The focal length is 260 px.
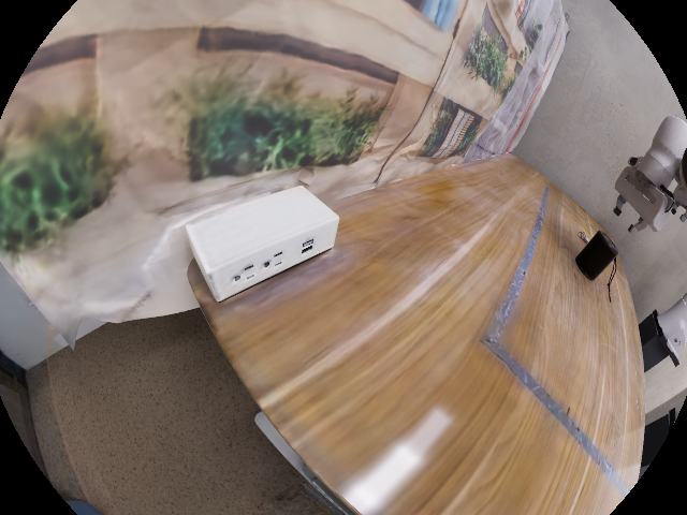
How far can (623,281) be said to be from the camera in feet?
1.61

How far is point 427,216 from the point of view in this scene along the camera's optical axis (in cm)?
38.7

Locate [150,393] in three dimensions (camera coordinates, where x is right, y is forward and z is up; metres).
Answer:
(-0.799, 0.739, -0.563)

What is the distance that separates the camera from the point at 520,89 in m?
0.59

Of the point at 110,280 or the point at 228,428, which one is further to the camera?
the point at 228,428

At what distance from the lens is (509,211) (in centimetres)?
49.9

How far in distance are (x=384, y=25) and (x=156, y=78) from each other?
0.688 ft

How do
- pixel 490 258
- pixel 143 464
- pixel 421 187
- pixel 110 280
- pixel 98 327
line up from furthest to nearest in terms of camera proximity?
1. pixel 98 327
2. pixel 143 464
3. pixel 421 187
4. pixel 490 258
5. pixel 110 280

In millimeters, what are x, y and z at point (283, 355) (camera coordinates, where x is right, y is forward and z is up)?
(-49, 195, -81)

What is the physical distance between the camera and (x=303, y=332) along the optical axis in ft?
0.70

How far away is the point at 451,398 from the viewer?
0.19m

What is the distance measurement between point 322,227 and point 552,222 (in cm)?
69.9

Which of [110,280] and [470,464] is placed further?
[110,280]

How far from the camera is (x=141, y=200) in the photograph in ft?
0.54

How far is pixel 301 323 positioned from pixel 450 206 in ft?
1.14

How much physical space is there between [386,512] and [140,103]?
337 mm

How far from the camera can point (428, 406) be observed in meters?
0.19
